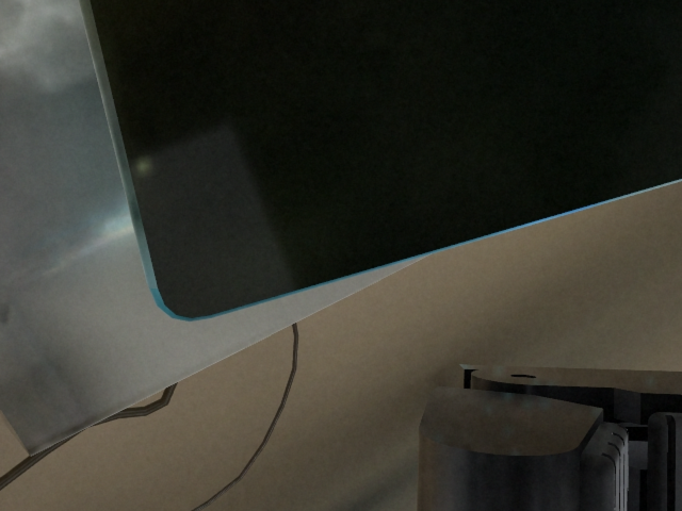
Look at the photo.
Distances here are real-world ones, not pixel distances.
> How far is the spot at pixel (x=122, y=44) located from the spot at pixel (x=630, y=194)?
13cm
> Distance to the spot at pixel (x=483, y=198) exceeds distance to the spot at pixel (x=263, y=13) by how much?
4cm farther.
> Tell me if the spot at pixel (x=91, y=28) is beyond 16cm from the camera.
No.
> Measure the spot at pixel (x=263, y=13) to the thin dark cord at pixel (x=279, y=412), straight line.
roughly 18cm
